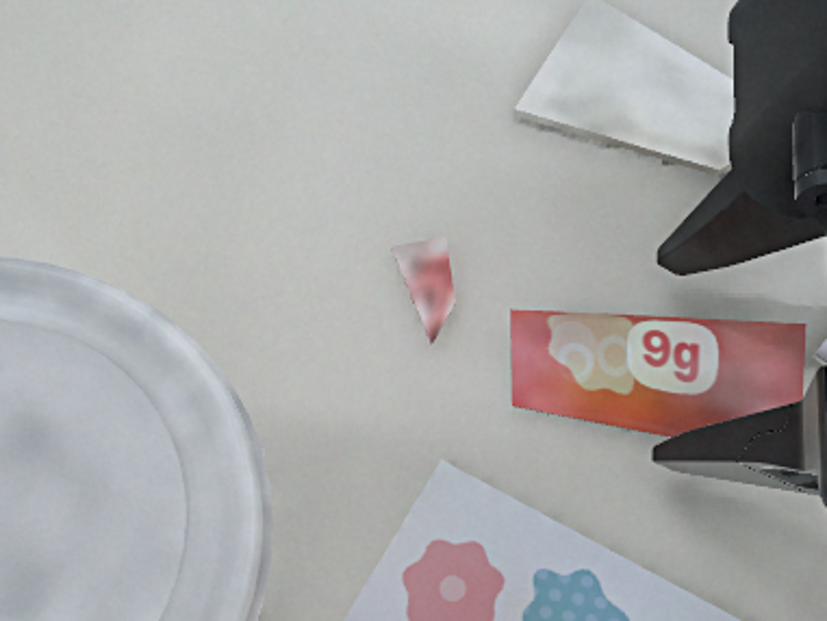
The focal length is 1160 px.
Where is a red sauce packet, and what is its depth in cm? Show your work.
Pixel: (602, 361)
Edges: (512, 369), (803, 383)
Size in pixels = √((803 − 512)² + (383 − 369)²) = 291 px
Physical size ≈ 8.0 cm
Depth = focal length × physical size ÷ size in pixels = 1160 × 8.0 ÷ 291 = 31.9 cm
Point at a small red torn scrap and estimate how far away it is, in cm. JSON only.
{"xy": [424, 272], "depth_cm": 32.0}
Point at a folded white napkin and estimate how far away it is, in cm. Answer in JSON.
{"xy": [665, 92], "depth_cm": 34.7}
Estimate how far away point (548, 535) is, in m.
0.292
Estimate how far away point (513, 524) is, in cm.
29.2
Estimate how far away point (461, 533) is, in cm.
29.0
